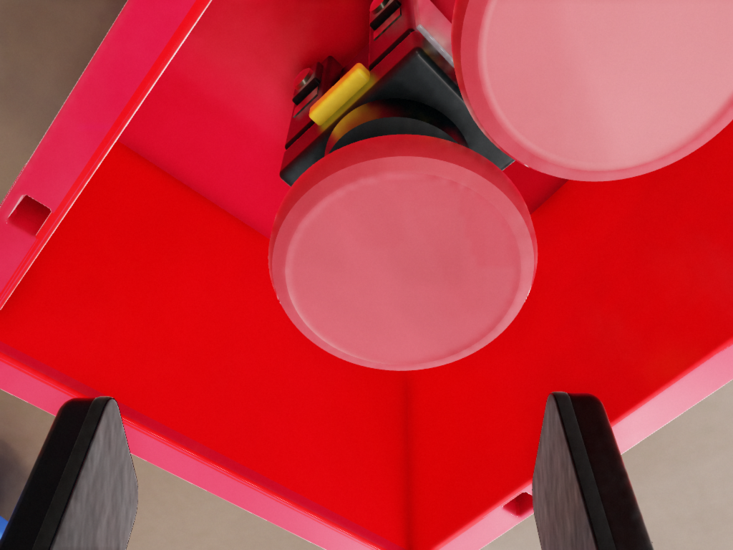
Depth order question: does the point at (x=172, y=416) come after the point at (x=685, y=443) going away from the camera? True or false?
False
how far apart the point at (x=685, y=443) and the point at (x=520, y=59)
Roughly 0.194 m
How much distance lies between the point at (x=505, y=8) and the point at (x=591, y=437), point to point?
Roughly 0.051 m
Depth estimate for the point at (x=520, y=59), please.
Roughly 0.096 m
